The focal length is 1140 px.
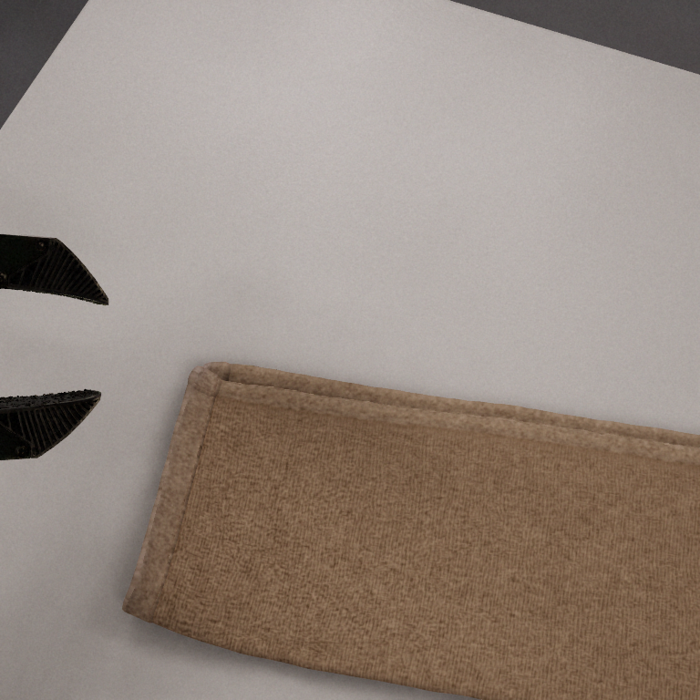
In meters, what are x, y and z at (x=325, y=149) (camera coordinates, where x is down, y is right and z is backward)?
(-0.132, -0.016, -0.750)

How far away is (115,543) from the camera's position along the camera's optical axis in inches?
25.73

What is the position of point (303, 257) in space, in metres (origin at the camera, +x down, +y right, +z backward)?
(-0.058, -0.030, -0.718)

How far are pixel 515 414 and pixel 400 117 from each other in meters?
0.224

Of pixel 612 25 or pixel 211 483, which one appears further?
pixel 612 25

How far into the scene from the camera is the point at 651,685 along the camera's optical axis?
0.581 m

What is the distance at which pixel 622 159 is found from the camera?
72.4 cm

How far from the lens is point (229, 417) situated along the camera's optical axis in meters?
0.664

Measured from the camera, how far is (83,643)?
0.632m

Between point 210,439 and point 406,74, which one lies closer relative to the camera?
point 210,439

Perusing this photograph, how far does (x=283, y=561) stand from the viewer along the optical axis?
63.0 centimetres

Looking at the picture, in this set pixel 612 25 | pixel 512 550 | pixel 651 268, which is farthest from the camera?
pixel 612 25

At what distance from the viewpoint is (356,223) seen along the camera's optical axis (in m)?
0.724

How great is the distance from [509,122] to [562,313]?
0.142 metres

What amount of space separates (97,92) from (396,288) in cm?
26.2

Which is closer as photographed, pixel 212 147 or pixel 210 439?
pixel 210 439

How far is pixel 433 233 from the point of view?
0.715m

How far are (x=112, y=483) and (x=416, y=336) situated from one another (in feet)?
0.656

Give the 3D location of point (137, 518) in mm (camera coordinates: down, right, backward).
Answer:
(97, -123, -658)

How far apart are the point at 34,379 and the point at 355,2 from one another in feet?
1.124

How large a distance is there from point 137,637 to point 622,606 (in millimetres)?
264

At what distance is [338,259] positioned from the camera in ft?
2.346

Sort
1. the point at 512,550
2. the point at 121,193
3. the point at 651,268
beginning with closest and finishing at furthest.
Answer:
the point at 512,550 → the point at 651,268 → the point at 121,193
